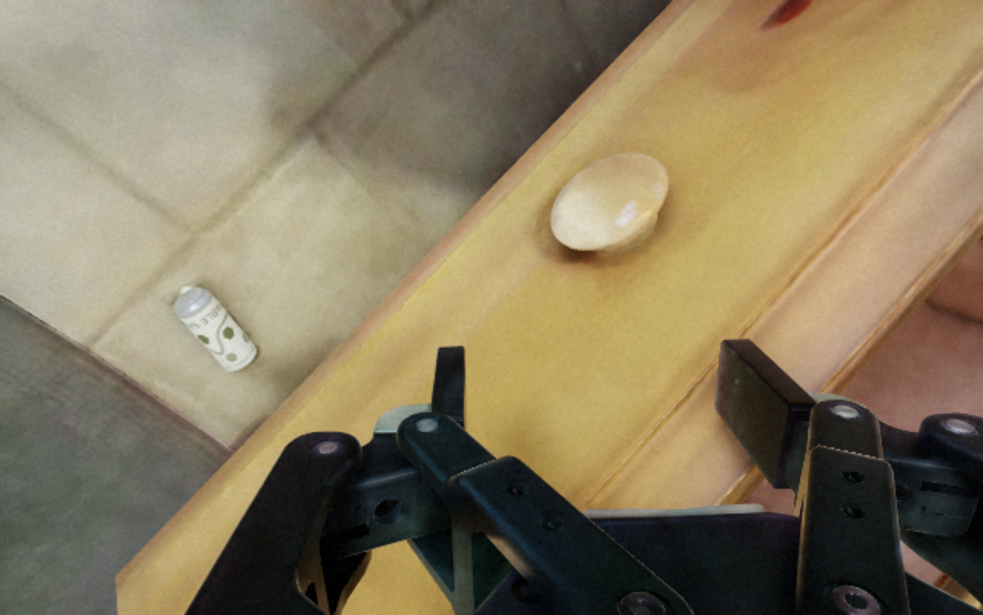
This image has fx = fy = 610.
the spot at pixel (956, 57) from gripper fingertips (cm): 15.5
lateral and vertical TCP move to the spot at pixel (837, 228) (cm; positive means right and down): [7.7, -3.3]
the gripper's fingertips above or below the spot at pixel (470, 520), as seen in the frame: above
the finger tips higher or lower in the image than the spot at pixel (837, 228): lower
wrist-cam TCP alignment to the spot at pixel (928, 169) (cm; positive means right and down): [10.3, -4.9]
